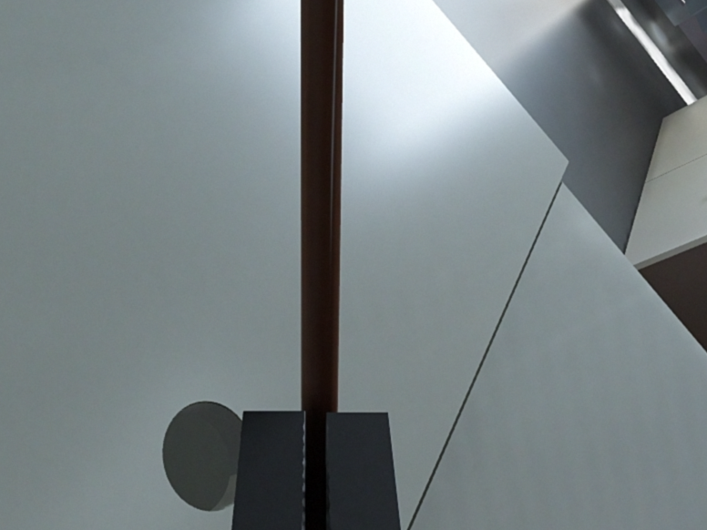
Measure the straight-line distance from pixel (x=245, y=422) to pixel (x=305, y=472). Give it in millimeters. 13
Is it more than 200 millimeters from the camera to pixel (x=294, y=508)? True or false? false
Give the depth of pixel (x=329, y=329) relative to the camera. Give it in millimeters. 111
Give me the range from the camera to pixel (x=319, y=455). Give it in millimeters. 111
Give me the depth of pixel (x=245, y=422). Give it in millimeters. 104
